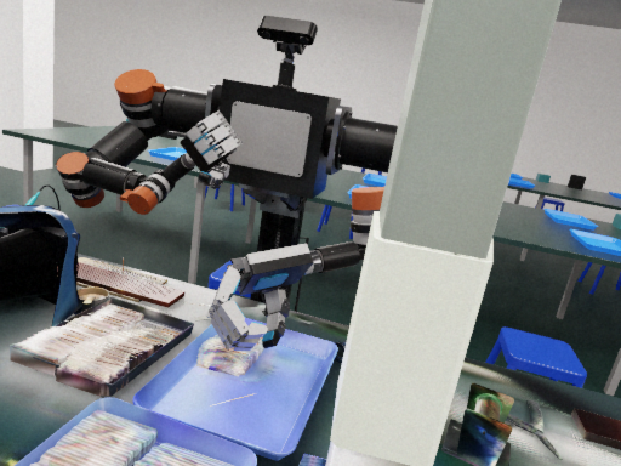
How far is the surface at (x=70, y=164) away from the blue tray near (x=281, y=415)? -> 93.9 cm.
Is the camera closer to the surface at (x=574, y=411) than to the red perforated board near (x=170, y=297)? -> Yes.
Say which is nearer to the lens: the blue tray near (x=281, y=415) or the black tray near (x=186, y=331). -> The blue tray.
